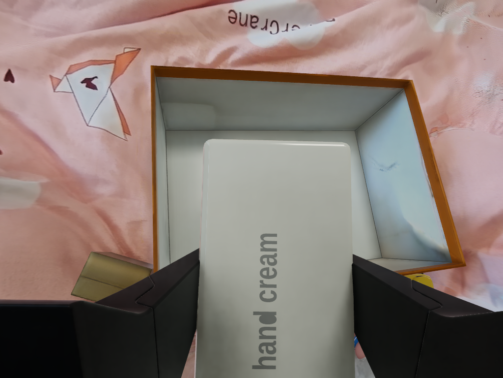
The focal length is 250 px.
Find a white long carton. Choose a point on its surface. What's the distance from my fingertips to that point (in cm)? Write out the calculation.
Where the fingertips would meet: at (265, 260), depth ≈ 10.8 cm
White long carton: at (273, 326), depth ≈ 8.4 cm
Ahead = object depth - fingertip depth = 8.4 - 10.8 = -2.4 cm
Right of the fingertips ≈ 0.1 cm
Down from the fingertips ≈ 1.6 cm
Distance = √(ahead² + right² + down²) = √((-2.4)² + 0.1² + 1.6²) = 2.9 cm
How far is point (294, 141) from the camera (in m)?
0.091
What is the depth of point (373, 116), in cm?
34.9
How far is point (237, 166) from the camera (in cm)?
8.9
